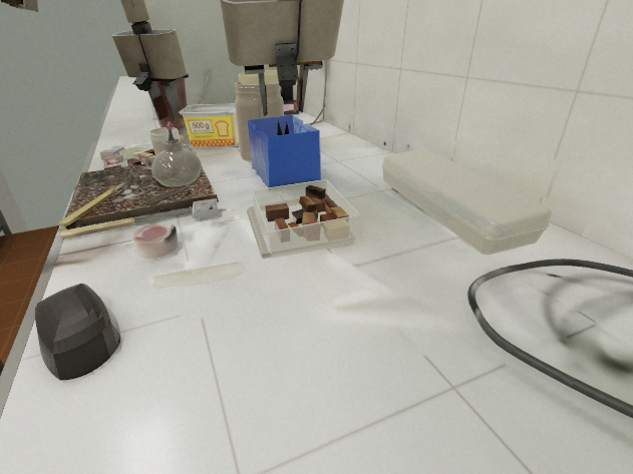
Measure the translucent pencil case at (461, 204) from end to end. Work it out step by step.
Actual size ≈ 24.2 cm
Edge pixels: (382, 166), (537, 241)
Size in the image = √((537 - 382)² + (241 - 166)²) = 172 px
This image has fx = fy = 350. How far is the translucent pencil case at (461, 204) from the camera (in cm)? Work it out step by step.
Distance = focal length · actual size / size in the image = 350 · 24.2 / 172 = 49.2 cm
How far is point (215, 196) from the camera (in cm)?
54.1
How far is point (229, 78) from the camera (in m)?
1.09
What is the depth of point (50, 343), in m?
0.27
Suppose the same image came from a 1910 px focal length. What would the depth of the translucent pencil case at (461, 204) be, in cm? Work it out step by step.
Distance = focal length · actual size / size in the image = 1910 · 24.2 / 172 = 268.7 cm
